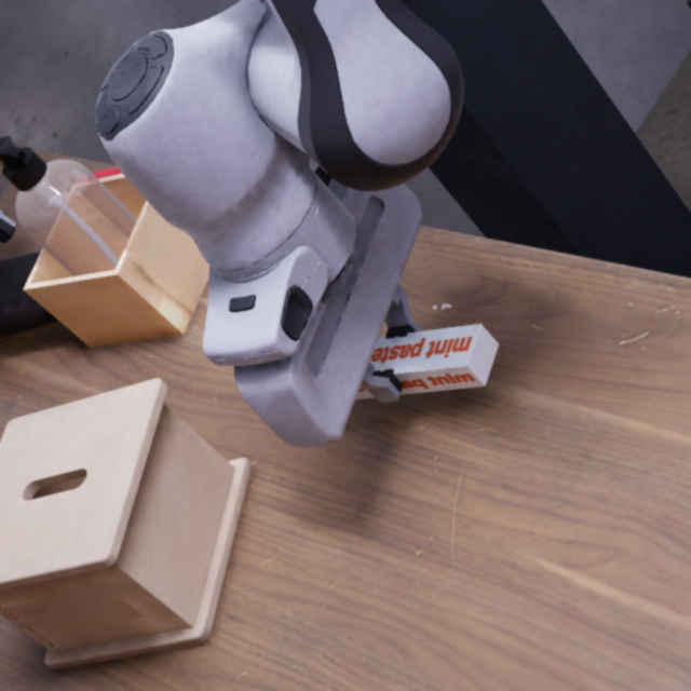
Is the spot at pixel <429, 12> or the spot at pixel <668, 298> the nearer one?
spot at pixel <668, 298>

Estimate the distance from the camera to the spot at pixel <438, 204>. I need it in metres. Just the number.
2.48

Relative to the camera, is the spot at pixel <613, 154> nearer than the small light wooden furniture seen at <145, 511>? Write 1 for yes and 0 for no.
0

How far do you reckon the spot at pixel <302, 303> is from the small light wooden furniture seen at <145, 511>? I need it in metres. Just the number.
0.21

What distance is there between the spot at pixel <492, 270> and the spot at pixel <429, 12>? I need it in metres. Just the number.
0.46

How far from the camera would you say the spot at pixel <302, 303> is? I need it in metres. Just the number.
1.10

